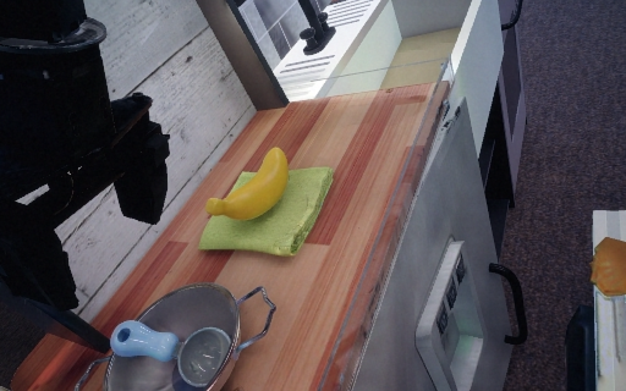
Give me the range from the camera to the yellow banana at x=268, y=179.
36.0 cm
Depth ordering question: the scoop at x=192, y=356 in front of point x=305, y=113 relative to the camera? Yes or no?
yes
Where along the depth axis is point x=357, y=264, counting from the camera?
29.6 cm
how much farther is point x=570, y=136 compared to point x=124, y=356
75.3 cm
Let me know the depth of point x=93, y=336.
32.2 cm
